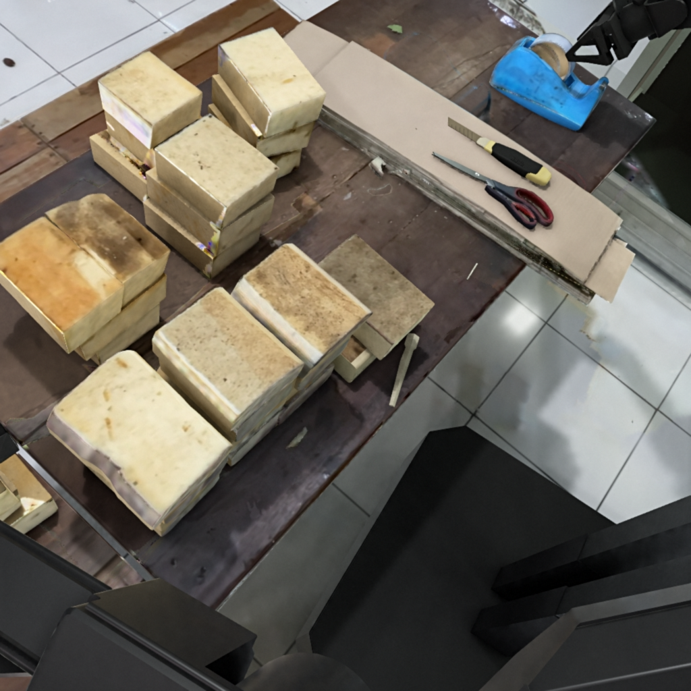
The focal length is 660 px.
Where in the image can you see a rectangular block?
(156, 295)

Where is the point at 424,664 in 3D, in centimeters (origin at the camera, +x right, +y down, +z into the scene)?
(14.8, 59.4, 123.7)

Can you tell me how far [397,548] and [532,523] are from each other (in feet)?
0.992

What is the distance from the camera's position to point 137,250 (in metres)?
0.767

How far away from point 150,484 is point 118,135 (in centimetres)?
56.1

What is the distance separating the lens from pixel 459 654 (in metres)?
1.256

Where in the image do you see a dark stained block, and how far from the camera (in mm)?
[119,249], 763 mm

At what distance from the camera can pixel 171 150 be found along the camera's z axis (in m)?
0.842

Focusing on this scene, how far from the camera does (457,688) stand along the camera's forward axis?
1229 millimetres

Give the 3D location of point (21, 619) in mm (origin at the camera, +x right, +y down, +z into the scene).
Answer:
(-178, 150, 365)

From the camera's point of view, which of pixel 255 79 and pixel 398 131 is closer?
pixel 255 79

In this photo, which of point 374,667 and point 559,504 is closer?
point 374,667

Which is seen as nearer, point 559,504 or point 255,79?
point 255,79

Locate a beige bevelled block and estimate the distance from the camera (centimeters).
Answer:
[205, 343], 67.6 centimeters

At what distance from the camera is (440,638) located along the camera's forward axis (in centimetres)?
126.3

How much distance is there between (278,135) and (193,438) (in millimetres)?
518

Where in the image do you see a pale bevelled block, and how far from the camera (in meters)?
(119, 400), 0.633 meters

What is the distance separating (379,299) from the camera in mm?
856

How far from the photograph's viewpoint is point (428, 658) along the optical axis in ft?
4.078

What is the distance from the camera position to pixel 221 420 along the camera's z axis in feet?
2.219

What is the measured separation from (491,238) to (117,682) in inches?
34.83
